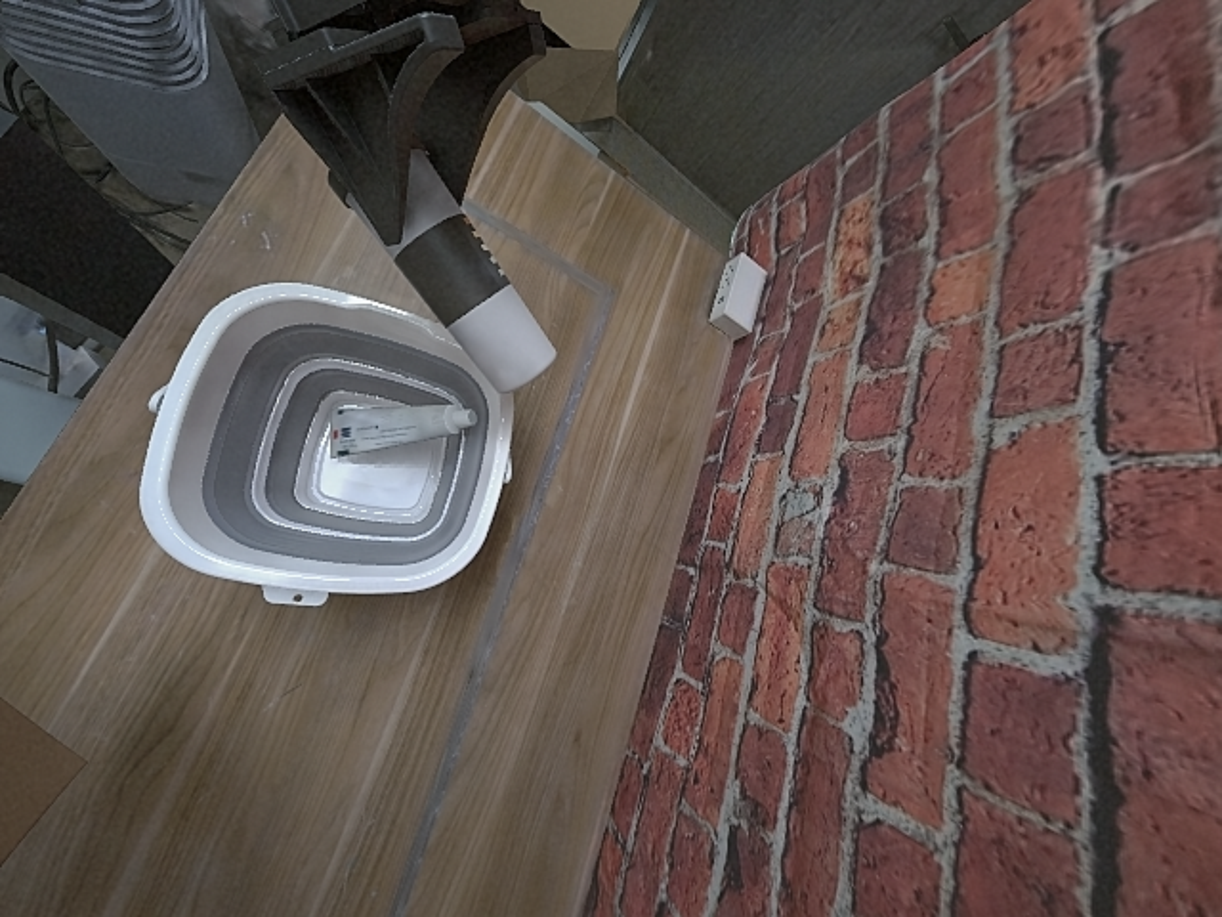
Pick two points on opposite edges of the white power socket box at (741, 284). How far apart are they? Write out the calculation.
Actual size: about 14.7 cm
Edge pixels: (727, 334), (749, 257)
Apparent size = sqrt((749 - 727)^2 + (334 - 257)^2) = 80 px
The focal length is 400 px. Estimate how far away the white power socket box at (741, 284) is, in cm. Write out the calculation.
Depth = focal length * actual size / apparent size = 400 * 14.7 / 80 = 73.5 cm
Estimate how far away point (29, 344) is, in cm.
92.1
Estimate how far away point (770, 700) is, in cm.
45.5
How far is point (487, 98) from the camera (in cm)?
23.9
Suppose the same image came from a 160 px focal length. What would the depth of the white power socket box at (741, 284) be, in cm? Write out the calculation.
Depth = focal length * actual size / apparent size = 160 * 14.7 / 80 = 29.4 cm
